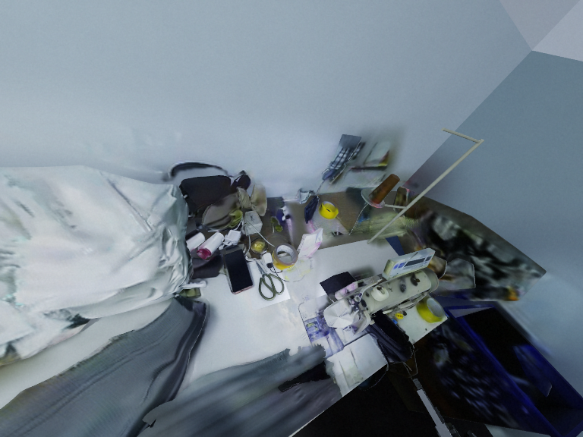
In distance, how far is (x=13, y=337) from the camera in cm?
39.8

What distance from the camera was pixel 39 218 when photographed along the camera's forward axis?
39.9 centimetres

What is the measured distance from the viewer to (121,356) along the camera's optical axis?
41.9 cm

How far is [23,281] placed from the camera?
38.3 centimetres

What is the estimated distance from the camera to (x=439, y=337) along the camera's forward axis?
944mm

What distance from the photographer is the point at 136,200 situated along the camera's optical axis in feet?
1.727

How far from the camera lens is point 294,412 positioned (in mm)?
489

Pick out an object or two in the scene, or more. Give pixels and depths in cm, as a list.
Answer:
- sewing machine [409,271]: 65.7 cm
- black phone [237,271]: 68.3 cm

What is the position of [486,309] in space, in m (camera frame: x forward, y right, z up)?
(1.029, 1.147, -0.532)

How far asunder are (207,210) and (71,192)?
333 millimetres

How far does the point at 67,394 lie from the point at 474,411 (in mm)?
1586

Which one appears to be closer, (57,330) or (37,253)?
(37,253)

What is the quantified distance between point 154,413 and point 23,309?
374 mm

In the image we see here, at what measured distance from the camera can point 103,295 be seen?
455 millimetres

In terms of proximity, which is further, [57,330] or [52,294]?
[57,330]

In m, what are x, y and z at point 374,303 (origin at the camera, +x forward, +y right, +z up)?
(0.540, 0.256, -0.263)

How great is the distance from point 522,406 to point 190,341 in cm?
134.0
